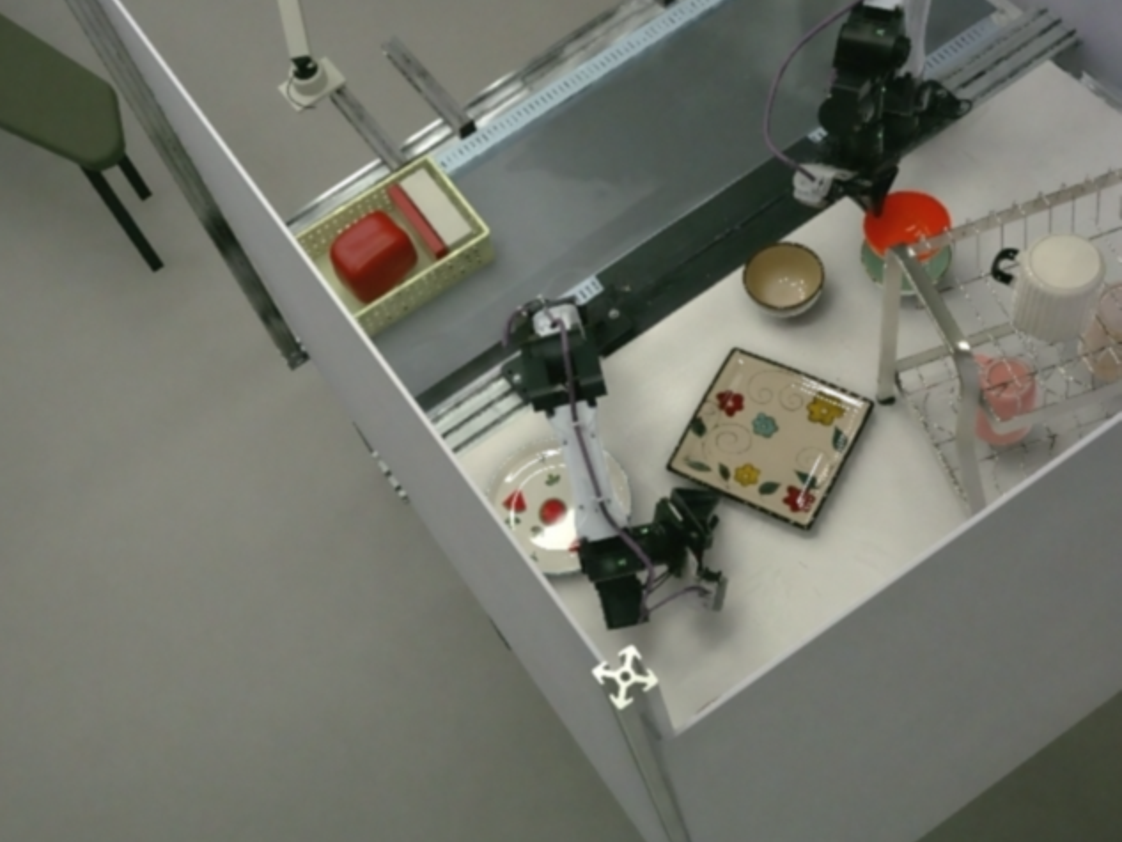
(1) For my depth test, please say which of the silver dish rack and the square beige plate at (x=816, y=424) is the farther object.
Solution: the square beige plate
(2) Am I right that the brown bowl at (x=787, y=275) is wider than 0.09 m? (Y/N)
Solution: Y
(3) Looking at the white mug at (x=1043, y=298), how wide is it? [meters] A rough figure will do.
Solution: 0.1 m
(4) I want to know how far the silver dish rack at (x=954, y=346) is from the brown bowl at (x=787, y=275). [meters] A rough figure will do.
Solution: 0.6 m
